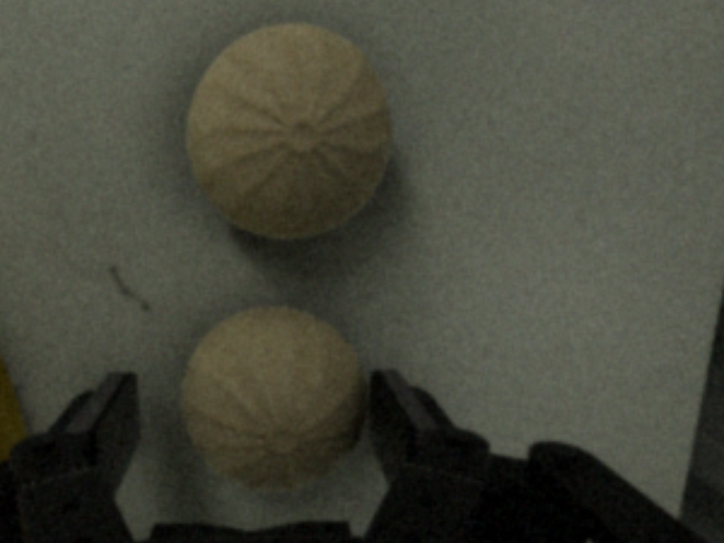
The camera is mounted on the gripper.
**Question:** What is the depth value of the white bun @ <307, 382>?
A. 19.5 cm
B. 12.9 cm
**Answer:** B

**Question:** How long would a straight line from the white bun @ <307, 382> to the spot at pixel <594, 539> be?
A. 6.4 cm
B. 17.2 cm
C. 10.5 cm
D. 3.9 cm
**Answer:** A

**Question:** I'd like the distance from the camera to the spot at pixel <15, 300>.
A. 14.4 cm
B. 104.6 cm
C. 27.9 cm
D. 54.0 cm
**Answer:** A

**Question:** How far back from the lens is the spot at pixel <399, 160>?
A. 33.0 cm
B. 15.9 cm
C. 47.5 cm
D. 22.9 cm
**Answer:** B

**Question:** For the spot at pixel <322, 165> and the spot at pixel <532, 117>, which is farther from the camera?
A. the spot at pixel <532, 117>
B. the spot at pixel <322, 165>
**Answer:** A

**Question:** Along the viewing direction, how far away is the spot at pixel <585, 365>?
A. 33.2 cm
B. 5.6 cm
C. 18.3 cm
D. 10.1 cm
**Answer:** C

